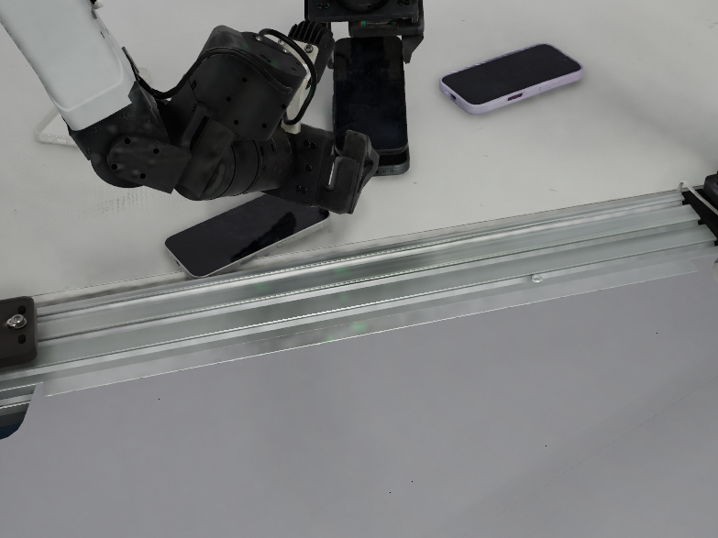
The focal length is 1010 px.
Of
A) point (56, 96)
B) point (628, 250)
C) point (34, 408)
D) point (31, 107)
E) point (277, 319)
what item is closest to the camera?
point (56, 96)

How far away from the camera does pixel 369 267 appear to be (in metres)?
0.881

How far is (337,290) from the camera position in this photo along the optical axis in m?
0.871

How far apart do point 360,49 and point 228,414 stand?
0.456m

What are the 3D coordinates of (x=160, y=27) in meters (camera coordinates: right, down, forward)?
(-0.245, -0.298, 1.255)

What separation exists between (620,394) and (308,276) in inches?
10.98

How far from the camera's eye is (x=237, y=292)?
0.860 metres

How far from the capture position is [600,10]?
4.112ft

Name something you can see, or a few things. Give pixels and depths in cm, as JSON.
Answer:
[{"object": "purple phone case", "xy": [485, 105], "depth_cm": 107.7}]

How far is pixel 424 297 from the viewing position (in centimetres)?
86.1

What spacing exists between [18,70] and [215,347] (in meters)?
0.555

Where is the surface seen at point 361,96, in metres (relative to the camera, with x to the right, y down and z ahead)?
(0.002, -0.172, 1.019)

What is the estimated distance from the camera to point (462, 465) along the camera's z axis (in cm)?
71.5

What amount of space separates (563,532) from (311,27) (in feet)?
1.472

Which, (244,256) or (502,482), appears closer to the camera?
(502,482)

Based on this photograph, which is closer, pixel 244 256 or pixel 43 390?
pixel 43 390

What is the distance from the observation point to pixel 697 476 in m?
0.704

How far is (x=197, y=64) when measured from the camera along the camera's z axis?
2.263 feet
